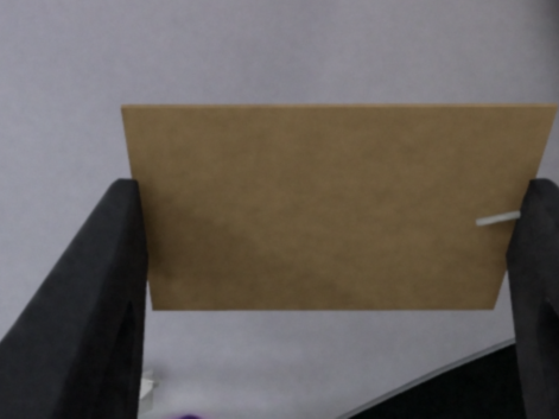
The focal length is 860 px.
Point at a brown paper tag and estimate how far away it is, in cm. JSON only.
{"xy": [259, 245], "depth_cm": 11.5}
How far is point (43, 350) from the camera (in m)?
0.076
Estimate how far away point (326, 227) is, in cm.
11.2
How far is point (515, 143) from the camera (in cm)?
10.2
